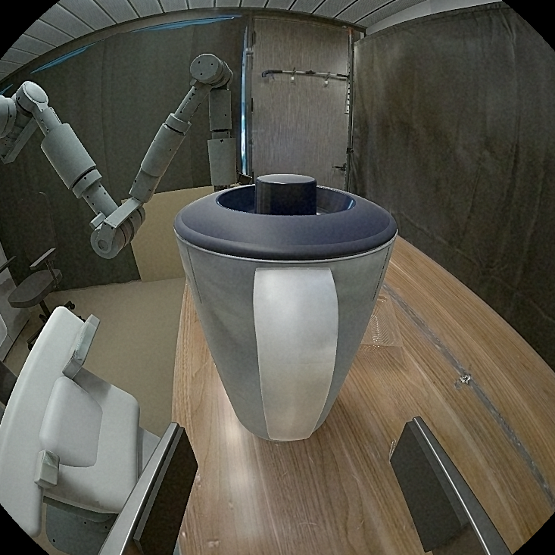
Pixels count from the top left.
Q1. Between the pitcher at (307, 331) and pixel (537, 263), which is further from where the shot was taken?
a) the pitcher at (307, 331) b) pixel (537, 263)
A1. b) pixel (537, 263)

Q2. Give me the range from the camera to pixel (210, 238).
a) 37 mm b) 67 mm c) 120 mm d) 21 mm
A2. c) 120 mm

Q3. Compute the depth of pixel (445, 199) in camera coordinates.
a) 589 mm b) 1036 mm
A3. a) 589 mm

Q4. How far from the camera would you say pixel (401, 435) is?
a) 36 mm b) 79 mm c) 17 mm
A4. b) 79 mm

